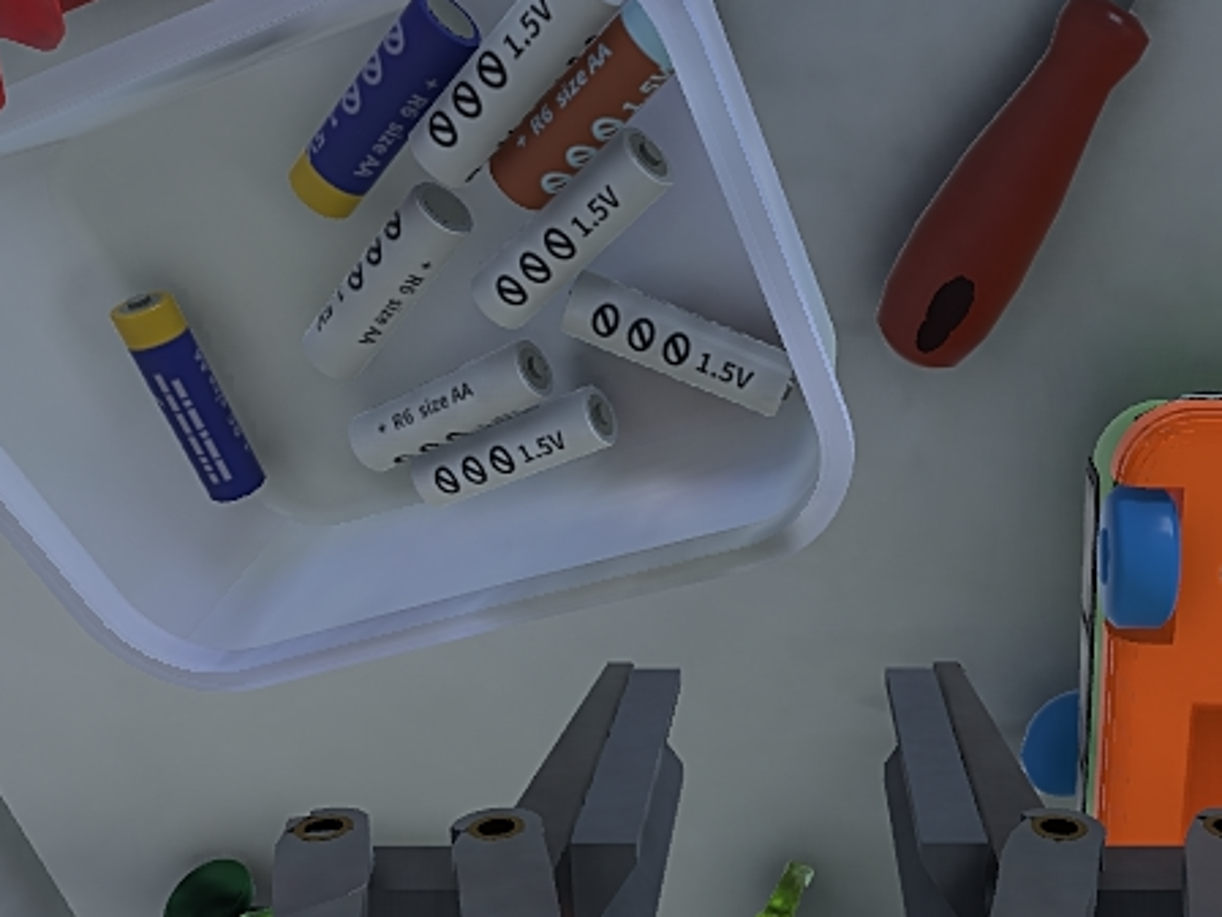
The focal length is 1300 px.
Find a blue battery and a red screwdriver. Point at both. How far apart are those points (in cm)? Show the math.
Blue battery: pixel (390, 110), depth ≈ 24.7 cm
Red screwdriver: pixel (1032, 134), depth ≈ 23.2 cm
Offset in the image plane ≈ 12.0 cm
Depth offset = 24.7 - 23.2 = 1.5 cm
Distance = √(offset in the image plane² + depth offset²) = √(12.0² + 1.5²) = 12.1 cm
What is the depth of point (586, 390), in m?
0.287
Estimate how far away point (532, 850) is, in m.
0.133
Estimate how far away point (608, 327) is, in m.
0.269
